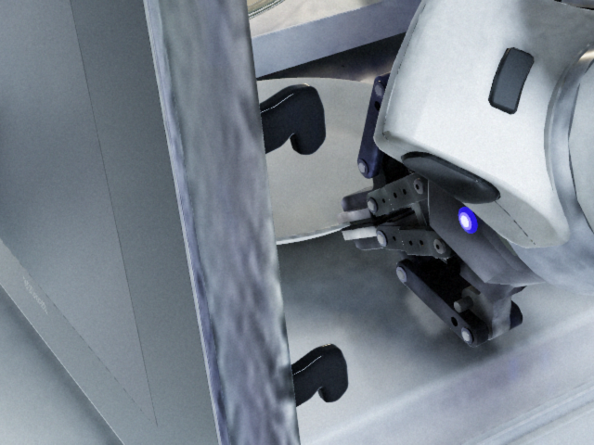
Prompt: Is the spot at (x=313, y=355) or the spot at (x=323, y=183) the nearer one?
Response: The spot at (x=313, y=355) is in front.

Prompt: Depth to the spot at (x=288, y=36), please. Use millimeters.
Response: I'd estimate 739 mm.

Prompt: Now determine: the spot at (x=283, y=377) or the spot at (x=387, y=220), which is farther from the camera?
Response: The spot at (x=387, y=220) is further away.

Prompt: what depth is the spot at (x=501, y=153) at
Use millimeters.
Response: Estimated at 362 mm.

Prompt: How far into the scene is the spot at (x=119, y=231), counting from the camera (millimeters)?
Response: Looks like 362 mm.

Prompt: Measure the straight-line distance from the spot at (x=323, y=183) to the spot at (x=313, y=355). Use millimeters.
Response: About 271 mm, straight-line.

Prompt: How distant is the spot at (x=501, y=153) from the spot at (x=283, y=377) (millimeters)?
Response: That's roughly 96 mm.

